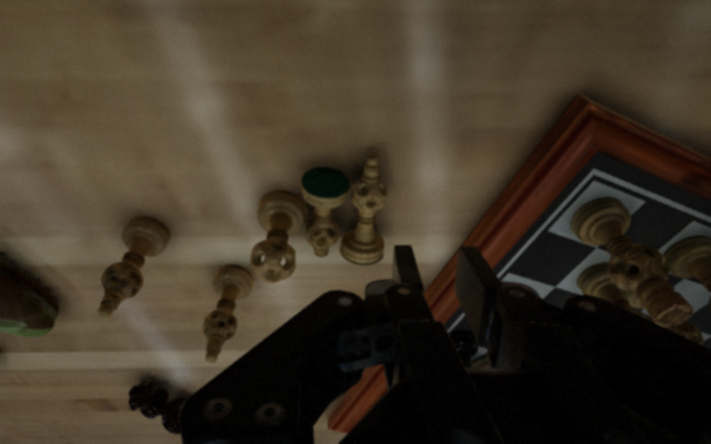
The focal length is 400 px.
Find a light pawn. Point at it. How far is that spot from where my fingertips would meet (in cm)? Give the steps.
Where the fingertips would meet: pixel (431, 265), depth ≈ 16.9 cm
Light pawn: pixel (139, 243), depth ≈ 25.1 cm
Forward = object depth − fingertip depth = 25.1 − 16.9 = 8.2 cm
Right of the fingertips ≈ -16.6 cm
Down from the fingertips ≈ -0.5 cm
Straight-line distance = √(forward² + right² + down²) = √(8.2² + (-16.6)² + (-0.5)²) = 18.5 cm
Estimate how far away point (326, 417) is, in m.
0.43
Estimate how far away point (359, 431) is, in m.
0.08
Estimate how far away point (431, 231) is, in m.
0.27
